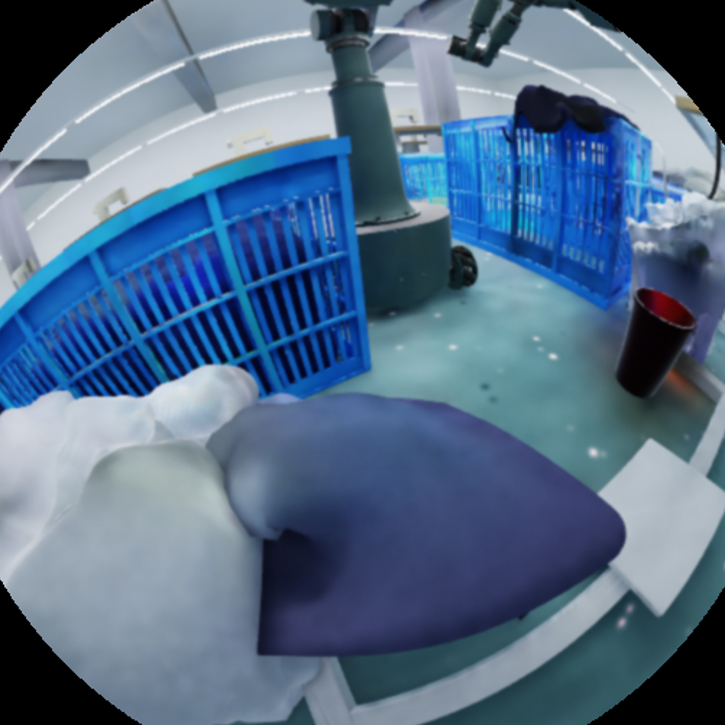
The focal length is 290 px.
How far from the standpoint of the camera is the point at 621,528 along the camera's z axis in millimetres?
100

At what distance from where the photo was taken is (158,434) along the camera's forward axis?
0.678 ft

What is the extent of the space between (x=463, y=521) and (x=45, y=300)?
62.7 cm

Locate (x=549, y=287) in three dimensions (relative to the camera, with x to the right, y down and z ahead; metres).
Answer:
(0.648, -0.264, 0.846)

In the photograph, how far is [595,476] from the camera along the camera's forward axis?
1.150ft

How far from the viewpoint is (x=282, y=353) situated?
0.613m

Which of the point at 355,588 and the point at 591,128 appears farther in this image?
the point at 591,128

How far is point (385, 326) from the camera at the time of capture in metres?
0.802

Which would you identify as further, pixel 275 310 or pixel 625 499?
pixel 275 310

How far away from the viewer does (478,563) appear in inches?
4.24

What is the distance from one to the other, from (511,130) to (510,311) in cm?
69.9

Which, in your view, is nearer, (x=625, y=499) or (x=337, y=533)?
(x=337, y=533)

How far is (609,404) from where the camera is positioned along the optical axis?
44.7cm

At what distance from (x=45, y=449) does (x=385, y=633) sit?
39.4cm

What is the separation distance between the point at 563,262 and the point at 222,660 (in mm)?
1158

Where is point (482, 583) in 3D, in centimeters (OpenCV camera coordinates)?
(5.6, 10.2, 9.9)

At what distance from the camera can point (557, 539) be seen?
0.108m
